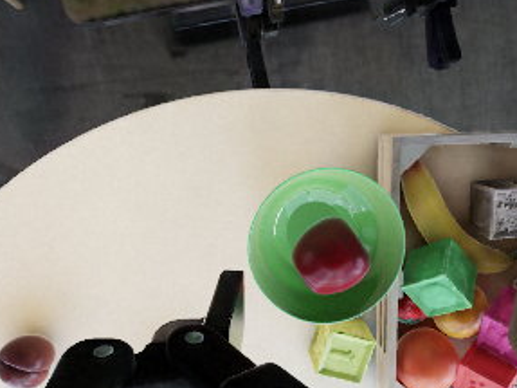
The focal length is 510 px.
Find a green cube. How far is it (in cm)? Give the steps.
Pixel: (444, 266)
Opposite edges: (430, 243), (447, 311)
Span in pixels = √((447 − 430)² + (311 − 243)²) = 70 px
Real span ≈ 7.4 cm
Distance = focal length × real span ÷ span in pixels = 510 × 7.4 ÷ 70 = 53.9 cm
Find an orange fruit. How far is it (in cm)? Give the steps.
Pixel: (422, 363)
Opposite edges: (396, 360), (458, 360)
Span in pixels = 458 − 396 = 62 px
Real span ≈ 6.7 cm
Distance = focal length × real span ÷ span in pixels = 510 × 6.7 ÷ 62 = 55.1 cm
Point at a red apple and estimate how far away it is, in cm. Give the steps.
Pixel: (330, 246)
Opposite edges: (309, 227), (350, 286)
Span in pixels = √((350 − 309)² + (286 − 227)²) = 72 px
Real span ≈ 7.2 cm
Distance = focal length × real span ÷ span in pixels = 510 × 7.2 ÷ 72 = 51.0 cm
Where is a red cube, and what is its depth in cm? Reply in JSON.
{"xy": [492, 387], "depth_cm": 53.9}
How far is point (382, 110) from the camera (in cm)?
53.9
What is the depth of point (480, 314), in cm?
54.3
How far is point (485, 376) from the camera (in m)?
0.533
